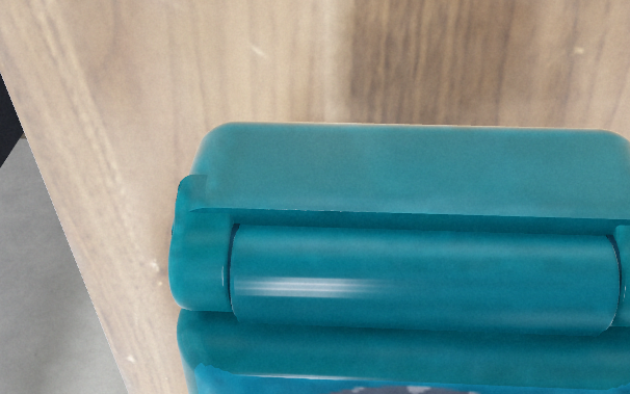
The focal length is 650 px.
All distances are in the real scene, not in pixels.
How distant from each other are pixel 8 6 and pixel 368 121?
0.119 metres

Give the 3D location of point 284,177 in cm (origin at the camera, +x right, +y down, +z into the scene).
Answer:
(-0.3, -0.2, 6.7)

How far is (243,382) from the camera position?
0.211ft

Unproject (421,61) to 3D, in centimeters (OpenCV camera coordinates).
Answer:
(3.4, -4.3, 20.5)

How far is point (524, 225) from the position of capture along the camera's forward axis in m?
0.062

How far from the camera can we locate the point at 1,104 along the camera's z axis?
2.084 feet

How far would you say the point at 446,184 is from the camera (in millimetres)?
65

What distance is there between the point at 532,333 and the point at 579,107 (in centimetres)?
16.8

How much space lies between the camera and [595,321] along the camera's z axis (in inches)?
2.38

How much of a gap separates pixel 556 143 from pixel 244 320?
0.038 m

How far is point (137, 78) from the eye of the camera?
21.7 centimetres

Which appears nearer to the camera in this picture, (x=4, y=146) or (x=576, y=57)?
(x=576, y=57)

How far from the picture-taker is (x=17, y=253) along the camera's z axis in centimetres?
113.1

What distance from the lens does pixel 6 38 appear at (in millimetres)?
210

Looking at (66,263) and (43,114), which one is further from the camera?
(66,263)

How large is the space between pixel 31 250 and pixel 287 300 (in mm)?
1183

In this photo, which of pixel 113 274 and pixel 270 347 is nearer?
pixel 270 347

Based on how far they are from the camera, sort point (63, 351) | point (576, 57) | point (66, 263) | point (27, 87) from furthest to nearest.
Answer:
point (66, 263)
point (63, 351)
point (27, 87)
point (576, 57)

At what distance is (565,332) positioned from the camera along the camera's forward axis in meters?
0.063

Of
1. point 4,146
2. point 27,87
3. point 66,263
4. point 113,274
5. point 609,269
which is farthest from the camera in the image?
point 66,263

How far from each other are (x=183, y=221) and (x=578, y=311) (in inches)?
1.54

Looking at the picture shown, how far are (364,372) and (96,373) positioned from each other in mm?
979

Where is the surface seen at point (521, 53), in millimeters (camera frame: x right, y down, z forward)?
(64, -45, 201)
